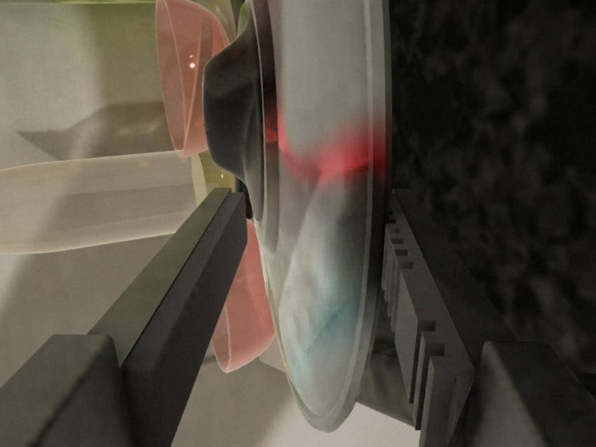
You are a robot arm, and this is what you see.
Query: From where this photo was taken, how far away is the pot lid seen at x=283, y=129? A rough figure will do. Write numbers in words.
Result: five inches
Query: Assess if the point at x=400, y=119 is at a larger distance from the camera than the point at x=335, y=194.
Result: yes
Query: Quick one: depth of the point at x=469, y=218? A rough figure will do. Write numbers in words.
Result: five inches
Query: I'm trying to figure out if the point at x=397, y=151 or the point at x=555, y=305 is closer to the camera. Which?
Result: the point at x=555, y=305
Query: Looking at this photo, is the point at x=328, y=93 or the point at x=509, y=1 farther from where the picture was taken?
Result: the point at x=509, y=1
